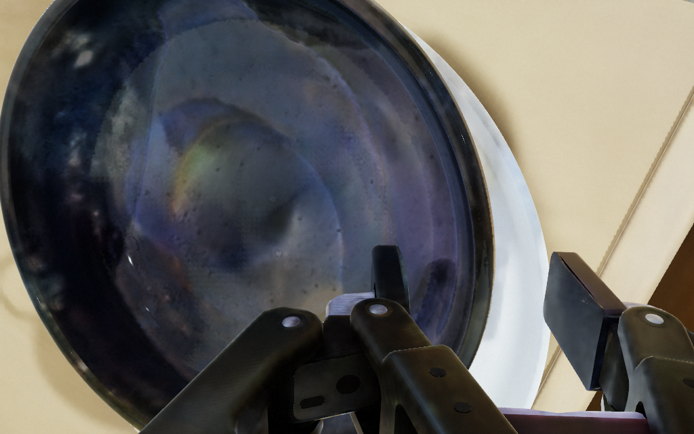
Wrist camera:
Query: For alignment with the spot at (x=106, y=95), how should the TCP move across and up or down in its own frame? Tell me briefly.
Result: Move 136 millimetres to the left and 42 millimetres up.
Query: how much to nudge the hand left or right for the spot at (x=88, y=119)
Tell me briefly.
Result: Around 144 millimetres to the left.
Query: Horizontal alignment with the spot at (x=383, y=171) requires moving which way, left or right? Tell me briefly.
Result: Hmm, left.
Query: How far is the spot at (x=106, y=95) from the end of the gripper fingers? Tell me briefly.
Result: About 161 millimetres straight-line.
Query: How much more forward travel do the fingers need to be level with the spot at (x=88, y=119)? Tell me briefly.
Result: Looks like 74 millimetres.
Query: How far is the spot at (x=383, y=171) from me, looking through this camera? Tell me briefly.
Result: Somewhere near 212 millimetres.
